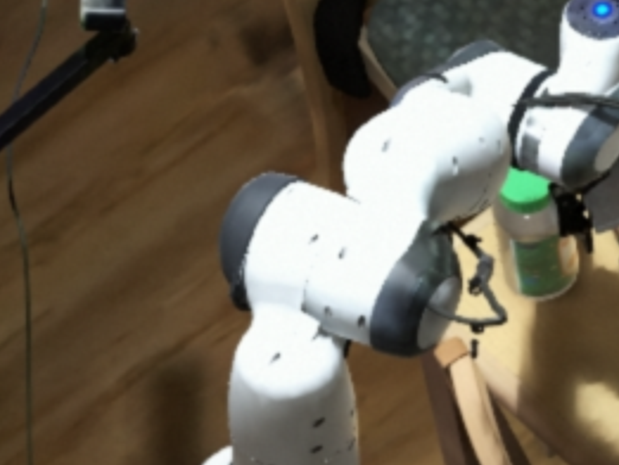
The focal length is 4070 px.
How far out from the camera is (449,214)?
3502mm

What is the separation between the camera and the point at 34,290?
17.251 feet

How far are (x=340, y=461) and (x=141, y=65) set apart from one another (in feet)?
6.64

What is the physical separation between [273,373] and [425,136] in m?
0.24

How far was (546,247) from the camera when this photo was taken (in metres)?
4.11

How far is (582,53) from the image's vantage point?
372.9 cm

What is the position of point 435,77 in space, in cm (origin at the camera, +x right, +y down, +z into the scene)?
(11.4, -14.1, 368.8)

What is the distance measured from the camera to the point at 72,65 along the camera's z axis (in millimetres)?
3890

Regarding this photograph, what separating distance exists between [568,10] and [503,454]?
47.4cm

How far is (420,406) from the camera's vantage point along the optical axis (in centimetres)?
506.6

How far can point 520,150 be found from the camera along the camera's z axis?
3744 mm

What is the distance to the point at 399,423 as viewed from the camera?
5056 millimetres

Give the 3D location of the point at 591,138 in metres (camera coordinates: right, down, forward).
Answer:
(0.258, -0.086, 3.718)

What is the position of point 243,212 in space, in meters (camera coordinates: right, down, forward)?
(-0.056, -0.017, 3.446)

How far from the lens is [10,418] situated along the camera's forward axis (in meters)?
5.14
